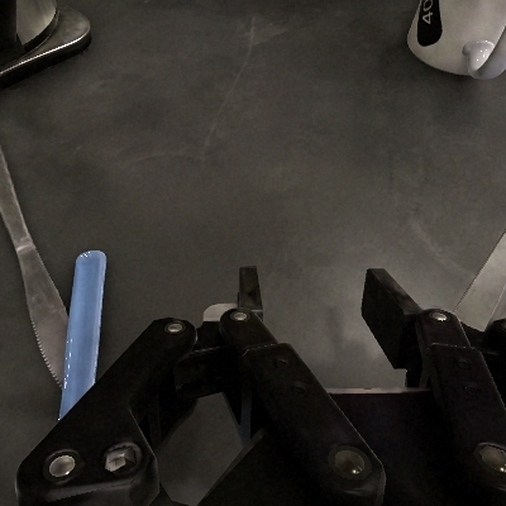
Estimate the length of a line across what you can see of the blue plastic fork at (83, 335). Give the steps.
Actual size: about 1.7 cm
Endpoints: (67, 334), (99, 337)
Size in pixels = sqrt((99 - 67)^2 + (337 - 334)^2) = 32 px
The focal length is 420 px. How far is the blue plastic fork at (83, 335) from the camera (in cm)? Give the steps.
Depth = focal length * actual size / size in pixels = 420 * 1.7 / 32 = 22.3 cm
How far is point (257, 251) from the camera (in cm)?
25.7
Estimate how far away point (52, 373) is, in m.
0.211
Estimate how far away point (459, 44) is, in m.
0.342
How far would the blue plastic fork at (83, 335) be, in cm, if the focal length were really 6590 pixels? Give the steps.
Depth = focal length * actual size / size in pixels = 6590 * 1.7 / 32 = 350.1 cm
